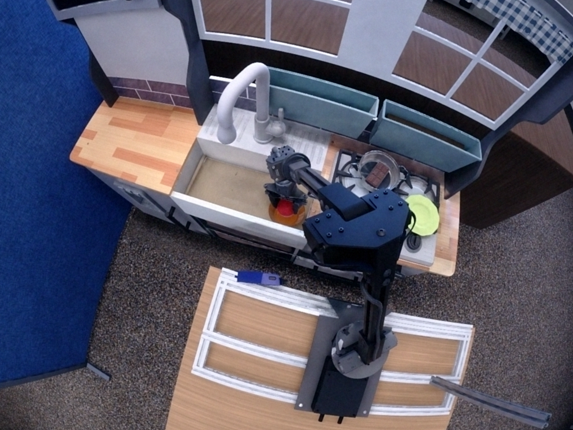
Give me the range from the camera to the silver metal pot near 368,159.
Options: 58 cm | 119 cm
58 cm
which of pixel 362,341 and the brown chocolate bar near 377,176 does the camera see from farther away
Options: pixel 362,341 | the brown chocolate bar near 377,176
the brown chocolate bar near 377,176
Give me the range from the camera to the faucet spout near 260,70.
Options: 21 cm | 6 cm | 11 cm | 39 cm
39 cm
Tell me the distance from the viewpoint to pixel 185,422.
Options: 71 cm | 25 cm | 42 cm
42 cm
how far away is pixel 132,221 from the camera in this shot
Options: 161 cm | 107 cm
107 cm
How much distance separates the camera from pixel 105,256?
Options: 138 cm | 94 cm
94 cm
Along the viewing direction, how far away is pixel 542,300?
Options: 14 cm | 53 cm | 27 cm | 104 cm
104 cm
